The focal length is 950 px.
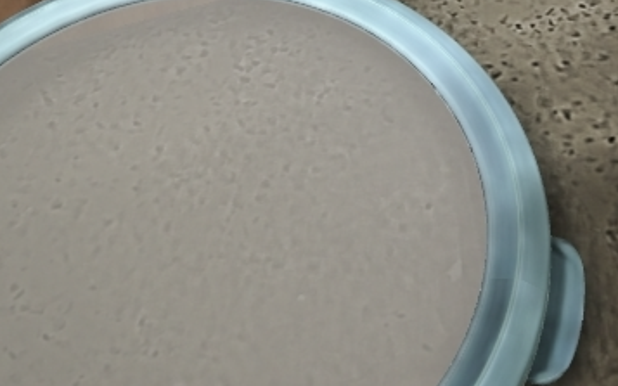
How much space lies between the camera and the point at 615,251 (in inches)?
11.14

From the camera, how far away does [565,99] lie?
1.028 ft

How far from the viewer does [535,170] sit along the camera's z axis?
0.935 feet

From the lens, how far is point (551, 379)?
26.0 centimetres

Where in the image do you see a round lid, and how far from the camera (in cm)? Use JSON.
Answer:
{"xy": [9, 291], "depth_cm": 27.5}

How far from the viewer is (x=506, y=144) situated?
285 millimetres

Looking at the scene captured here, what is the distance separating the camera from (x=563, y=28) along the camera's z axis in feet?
1.079

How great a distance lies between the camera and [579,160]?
301mm

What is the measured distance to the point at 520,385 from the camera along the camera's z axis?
0.252 metres
